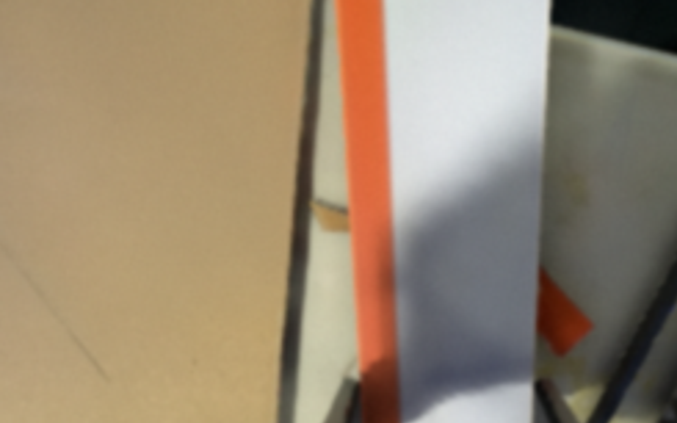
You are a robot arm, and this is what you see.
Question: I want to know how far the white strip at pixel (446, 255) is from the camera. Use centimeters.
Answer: 14 centimeters

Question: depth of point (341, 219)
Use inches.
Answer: 6 inches

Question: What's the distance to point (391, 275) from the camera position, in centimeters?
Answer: 14 centimeters

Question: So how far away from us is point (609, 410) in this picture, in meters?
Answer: 0.15 meters

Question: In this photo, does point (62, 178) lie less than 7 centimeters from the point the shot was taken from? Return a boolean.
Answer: false

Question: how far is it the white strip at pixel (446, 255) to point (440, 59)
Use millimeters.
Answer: 57 millimeters

